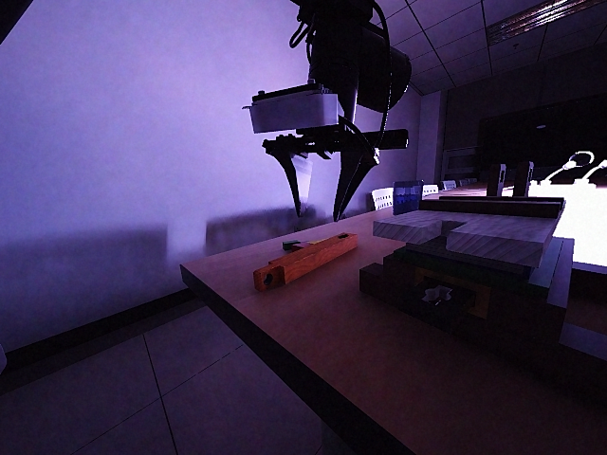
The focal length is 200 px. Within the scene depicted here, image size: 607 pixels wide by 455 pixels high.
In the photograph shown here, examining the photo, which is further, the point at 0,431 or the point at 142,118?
the point at 142,118

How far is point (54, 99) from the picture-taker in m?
1.016

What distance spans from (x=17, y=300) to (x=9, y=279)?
0.392 feet

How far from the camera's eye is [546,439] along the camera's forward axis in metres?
0.078

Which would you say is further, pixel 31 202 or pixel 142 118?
pixel 142 118

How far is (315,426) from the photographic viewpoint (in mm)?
716

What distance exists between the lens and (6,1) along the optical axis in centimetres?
14.4

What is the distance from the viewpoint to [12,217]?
96.7 centimetres

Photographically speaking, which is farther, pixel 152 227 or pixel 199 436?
pixel 152 227

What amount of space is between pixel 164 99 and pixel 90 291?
1.297 m

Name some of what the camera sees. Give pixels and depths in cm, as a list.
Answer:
- post (519, 184): 17.9 cm
- board (493, 236): 8.4 cm
- beam (301, 263): 22.5 cm

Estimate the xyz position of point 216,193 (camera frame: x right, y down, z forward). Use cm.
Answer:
(-71.8, -27.9, 164.4)

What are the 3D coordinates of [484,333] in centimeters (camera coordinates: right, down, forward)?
(10.6, 6.2, 11.6)

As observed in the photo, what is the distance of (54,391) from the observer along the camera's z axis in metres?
0.894

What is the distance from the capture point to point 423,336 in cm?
13.1

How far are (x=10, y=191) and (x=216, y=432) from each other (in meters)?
1.446

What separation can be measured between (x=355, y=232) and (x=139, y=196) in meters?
1.486

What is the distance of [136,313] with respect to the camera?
52.96 inches
